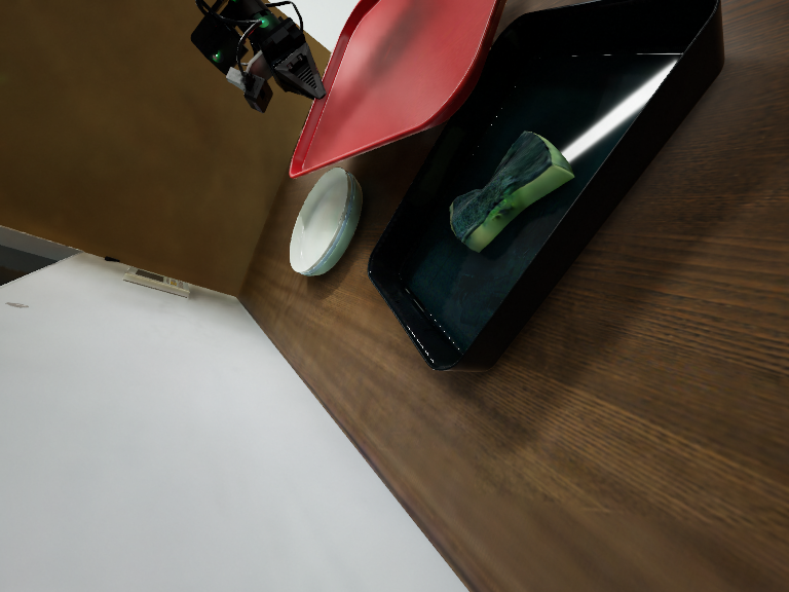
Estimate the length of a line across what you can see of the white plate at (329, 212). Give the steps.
True span: about 18.7 cm
Edges: (297, 272), (343, 168)
Span in pixels = sqrt((343 - 297)^2 + (272 - 168)^2) = 114 px
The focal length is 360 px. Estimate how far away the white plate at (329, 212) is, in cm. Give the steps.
Distance from the camera = focal length * true span / span in pixels = 360 * 18.7 / 114 = 59.1 cm
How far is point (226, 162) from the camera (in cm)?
98.3
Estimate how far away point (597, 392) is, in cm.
20.9
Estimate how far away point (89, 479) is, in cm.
20.6
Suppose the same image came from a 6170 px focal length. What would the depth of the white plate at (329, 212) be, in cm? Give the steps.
Distance from the camera = focal length * true span / span in pixels = 6170 * 18.7 / 114 = 1012.1 cm
